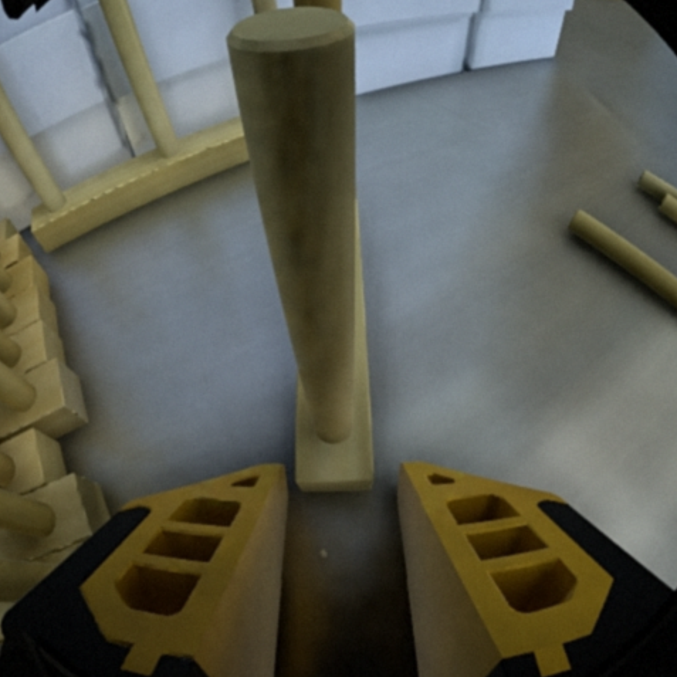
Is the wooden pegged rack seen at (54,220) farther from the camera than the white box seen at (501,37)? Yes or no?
No
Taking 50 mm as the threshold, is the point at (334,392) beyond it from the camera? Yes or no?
Yes
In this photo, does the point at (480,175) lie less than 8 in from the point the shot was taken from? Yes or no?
Yes
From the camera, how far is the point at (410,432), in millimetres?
108 mm
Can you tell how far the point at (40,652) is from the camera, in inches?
0.4 in
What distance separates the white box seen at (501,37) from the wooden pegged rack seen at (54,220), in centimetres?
26.3 cm
